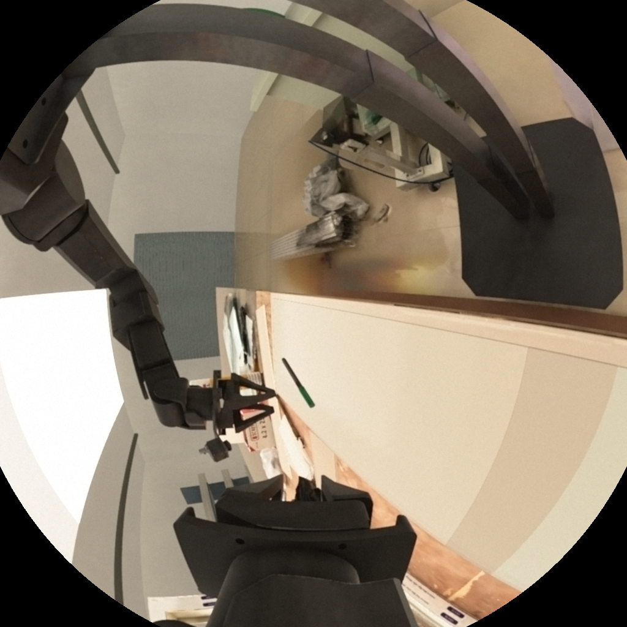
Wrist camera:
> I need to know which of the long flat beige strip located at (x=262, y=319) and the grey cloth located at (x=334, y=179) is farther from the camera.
grey cloth
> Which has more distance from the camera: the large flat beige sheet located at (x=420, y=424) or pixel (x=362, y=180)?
pixel (x=362, y=180)
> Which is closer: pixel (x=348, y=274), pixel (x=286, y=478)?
pixel (x=286, y=478)
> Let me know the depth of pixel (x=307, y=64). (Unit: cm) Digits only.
15.1
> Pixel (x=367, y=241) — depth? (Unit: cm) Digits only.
156.0
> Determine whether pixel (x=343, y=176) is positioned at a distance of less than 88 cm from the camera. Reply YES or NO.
NO
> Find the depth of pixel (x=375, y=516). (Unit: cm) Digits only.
26.2
